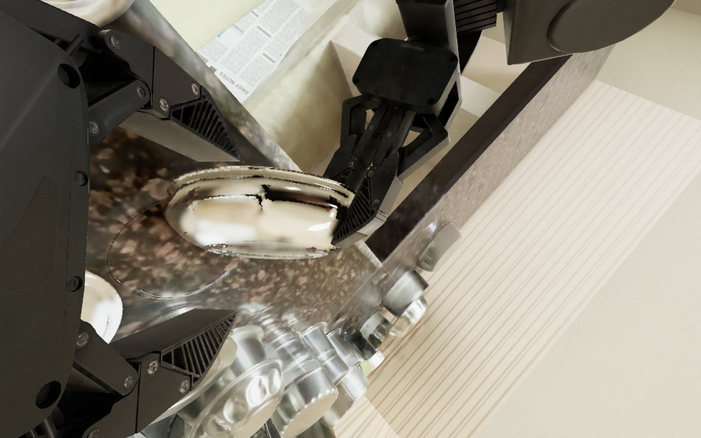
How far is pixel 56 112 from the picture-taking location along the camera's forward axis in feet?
0.212

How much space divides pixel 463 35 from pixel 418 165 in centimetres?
15.7

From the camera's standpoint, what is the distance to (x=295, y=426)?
2.040 ft

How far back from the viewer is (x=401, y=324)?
1.242 metres

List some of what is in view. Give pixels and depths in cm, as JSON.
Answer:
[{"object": "round silver metal container", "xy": [311, 387], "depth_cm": 62.1}, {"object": "shiny silver metal dish", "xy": [244, 219], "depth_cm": 21.7}, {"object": "dimpled metal dish", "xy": [263, 378], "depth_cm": 52.6}, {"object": "metal cooking pot", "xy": [399, 295], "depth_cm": 127.5}]

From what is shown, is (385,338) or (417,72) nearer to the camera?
(417,72)

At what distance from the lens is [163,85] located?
116 mm

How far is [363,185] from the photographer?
0.250 metres

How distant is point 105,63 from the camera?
0.328 feet

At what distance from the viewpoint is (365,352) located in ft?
3.971

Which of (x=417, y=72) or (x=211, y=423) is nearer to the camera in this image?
(x=417, y=72)

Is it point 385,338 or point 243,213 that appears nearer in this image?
point 243,213

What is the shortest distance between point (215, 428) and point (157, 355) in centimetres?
48.4

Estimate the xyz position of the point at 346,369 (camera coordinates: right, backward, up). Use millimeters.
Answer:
(-10, -809, -400)

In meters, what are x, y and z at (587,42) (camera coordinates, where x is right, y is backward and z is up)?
(0.186, -0.239, 0.139)

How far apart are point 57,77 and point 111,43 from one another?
0.038m

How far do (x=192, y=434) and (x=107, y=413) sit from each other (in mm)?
516

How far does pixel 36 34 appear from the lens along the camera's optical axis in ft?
0.200
